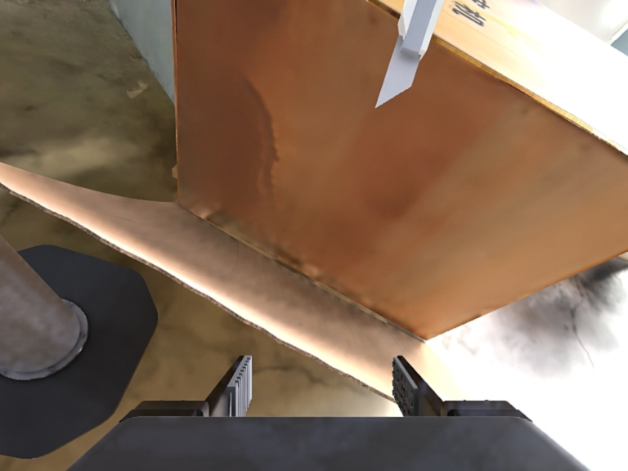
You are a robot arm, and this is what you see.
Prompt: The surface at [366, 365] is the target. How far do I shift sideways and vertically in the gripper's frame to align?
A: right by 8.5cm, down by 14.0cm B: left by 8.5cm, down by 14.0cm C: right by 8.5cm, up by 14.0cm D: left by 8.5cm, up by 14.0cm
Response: A

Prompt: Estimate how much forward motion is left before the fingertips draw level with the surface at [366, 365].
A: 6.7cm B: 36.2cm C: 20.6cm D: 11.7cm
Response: B

